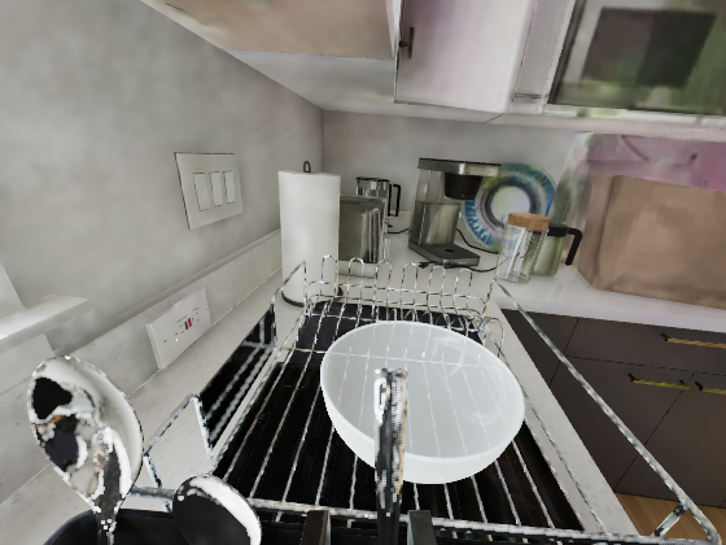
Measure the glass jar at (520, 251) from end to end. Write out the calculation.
Real span ≈ 21.5 cm
Edges: (513, 284), (529, 212)
Apparent span = √((529 − 513)² + (284 − 212)²) = 74 px
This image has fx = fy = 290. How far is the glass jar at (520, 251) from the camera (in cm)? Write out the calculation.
Distance from the camera = focal length × real span / apparent span = 290 × 21.5 / 74 = 84.3 cm
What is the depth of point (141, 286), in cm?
42.8
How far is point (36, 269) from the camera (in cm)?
30.0
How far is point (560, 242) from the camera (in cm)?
93.7
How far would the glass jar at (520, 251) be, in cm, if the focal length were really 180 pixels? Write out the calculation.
Distance from the camera = focal length × real span / apparent span = 180 × 21.5 / 74 = 52.3 cm
